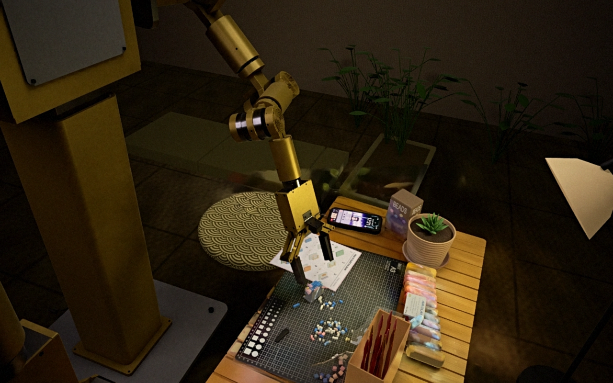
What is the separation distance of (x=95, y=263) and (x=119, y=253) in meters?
0.064

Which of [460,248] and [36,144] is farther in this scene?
[460,248]

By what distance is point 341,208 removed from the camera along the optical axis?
1.356 m

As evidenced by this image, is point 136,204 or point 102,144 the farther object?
point 136,204

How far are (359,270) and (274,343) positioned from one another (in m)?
0.322

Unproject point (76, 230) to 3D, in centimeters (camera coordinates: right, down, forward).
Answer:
(-48.1, 8.2, 89.9)

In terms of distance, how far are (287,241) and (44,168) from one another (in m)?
0.506

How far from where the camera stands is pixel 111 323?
1.054 m

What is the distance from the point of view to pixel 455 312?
1058 millimetres

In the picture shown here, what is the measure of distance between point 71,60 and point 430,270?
0.932 m

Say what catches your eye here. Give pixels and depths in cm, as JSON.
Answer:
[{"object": "black cutting mat", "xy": [373, 280], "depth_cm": 112.5}, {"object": "printed box", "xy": [398, 212], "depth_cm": 123.4}, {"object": "black phone", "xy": [344, 219], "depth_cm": 131.6}, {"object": "ribbed pot", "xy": [435, 229], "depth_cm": 113.6}, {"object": "floor lamp", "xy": [590, 193], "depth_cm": 77.0}]

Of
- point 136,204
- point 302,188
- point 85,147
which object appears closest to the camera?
point 85,147

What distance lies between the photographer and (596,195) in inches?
30.29

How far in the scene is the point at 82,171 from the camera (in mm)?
832

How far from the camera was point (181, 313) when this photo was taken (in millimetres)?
1317

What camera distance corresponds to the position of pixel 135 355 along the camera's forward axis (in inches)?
45.79

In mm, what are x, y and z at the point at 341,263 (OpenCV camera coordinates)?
(94, 196, 1169)

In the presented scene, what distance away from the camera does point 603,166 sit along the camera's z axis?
794 mm
